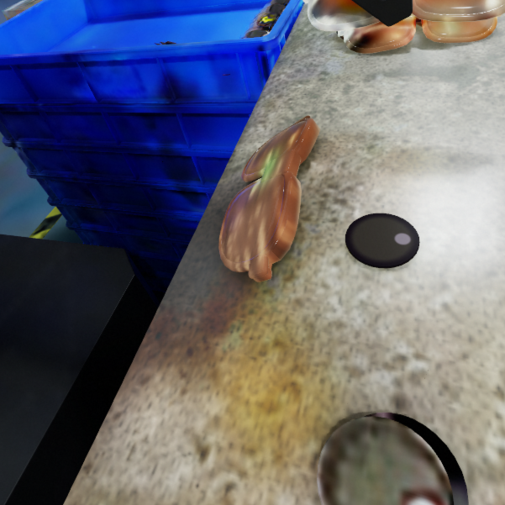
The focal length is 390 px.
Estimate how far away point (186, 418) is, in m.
0.147
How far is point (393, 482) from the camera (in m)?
0.117
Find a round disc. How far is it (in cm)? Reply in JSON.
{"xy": [412, 502], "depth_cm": 11.3}
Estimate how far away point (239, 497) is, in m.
0.126
